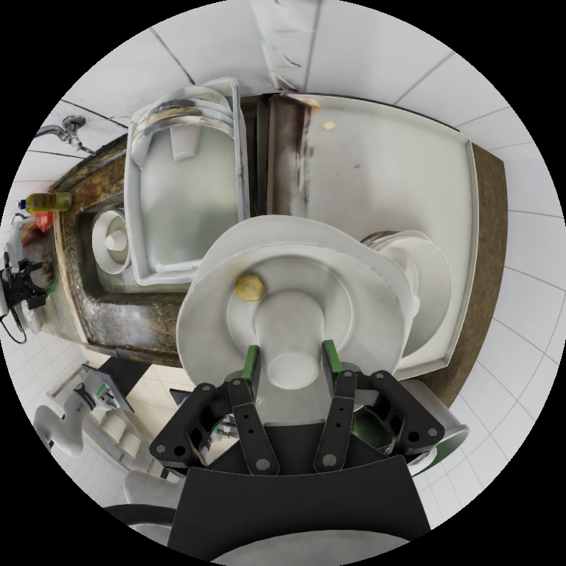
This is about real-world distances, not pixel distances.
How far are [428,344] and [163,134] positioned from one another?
0.676m

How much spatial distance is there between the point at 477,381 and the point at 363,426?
54.4cm

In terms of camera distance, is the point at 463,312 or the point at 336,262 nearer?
the point at 336,262

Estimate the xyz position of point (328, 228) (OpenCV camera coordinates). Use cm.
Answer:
(2.7, -3.3, 11.3)

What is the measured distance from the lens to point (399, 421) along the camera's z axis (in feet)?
0.263

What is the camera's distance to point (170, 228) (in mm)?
276

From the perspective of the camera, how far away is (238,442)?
69mm

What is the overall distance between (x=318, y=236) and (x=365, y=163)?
0.244 m

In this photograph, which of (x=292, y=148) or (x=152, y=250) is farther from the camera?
(x=152, y=250)

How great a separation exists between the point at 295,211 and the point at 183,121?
0.664 feet

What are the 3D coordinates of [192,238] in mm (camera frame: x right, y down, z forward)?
(-140, -69, 282)

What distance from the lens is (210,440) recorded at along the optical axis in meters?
0.414

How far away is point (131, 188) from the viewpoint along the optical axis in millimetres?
232

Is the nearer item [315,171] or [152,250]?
[315,171]

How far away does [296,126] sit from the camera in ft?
0.787

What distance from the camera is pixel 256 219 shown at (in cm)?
11.3

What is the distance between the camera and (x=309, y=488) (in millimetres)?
24
